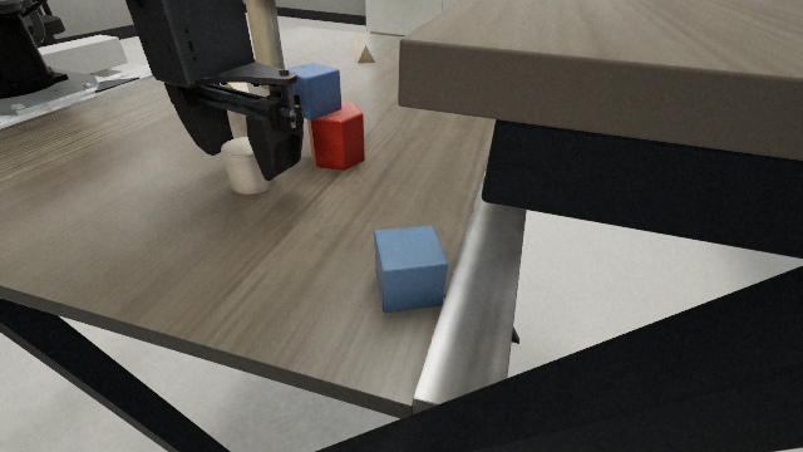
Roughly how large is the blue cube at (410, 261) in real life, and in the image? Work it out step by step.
Physical span ≈ 4.0 cm
Endpoints: (408, 227), (415, 308)
Span in the image = √((415 - 408)² + (308 - 227)²) = 81 px
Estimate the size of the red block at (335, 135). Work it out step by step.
Physical span ≈ 4.2 cm
Endpoints: (335, 111), (337, 169)
Span in the image = √((337 - 335)² + (169 - 111)²) = 58 px
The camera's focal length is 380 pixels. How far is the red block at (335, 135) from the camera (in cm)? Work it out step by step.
Distance = focal length · physical span / span in the image = 380 · 4.2 / 58 = 27.5 cm
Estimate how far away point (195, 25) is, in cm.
18.1
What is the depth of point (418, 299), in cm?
17.9
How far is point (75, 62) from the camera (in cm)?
57.2
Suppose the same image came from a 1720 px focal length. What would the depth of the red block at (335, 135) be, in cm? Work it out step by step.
Distance = focal length · physical span / span in the image = 1720 · 4.2 / 58 = 124.6 cm
